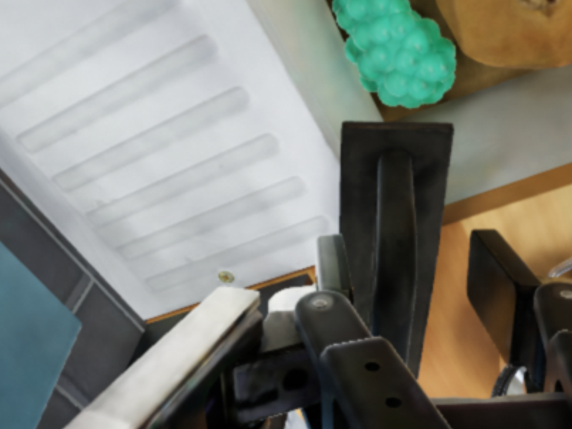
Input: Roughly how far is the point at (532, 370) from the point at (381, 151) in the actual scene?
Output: 8.3 cm
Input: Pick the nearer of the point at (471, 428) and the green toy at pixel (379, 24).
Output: the point at (471, 428)
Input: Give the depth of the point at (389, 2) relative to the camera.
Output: 23.9 cm
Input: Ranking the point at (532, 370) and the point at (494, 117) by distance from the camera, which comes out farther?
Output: the point at (494, 117)
